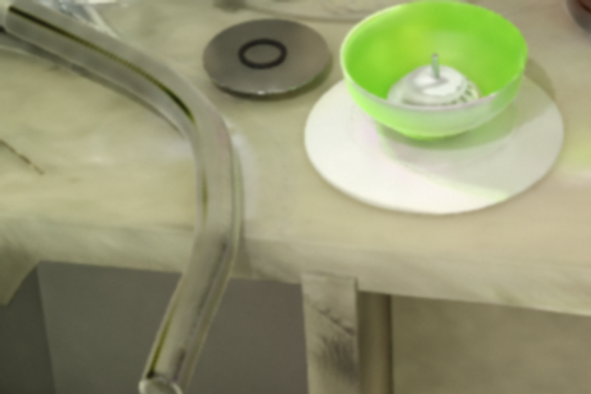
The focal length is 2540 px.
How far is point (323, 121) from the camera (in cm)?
220.6
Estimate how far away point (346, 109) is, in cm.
220.5
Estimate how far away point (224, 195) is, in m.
2.091
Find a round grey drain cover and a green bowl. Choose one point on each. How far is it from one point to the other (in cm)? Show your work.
Round grey drain cover: at (297, 40), depth: about 229.1 cm
Green bowl: at (427, 32), depth: about 222.9 cm
Difference across the image: about 11.7 cm
Depth difference = 229.1 - 222.9 = 6.2 cm
Distance = sqrt(difference across the image^2 + depth difference^2) = sqrt(11.7^2 + 6.2^2) = 13.2 cm
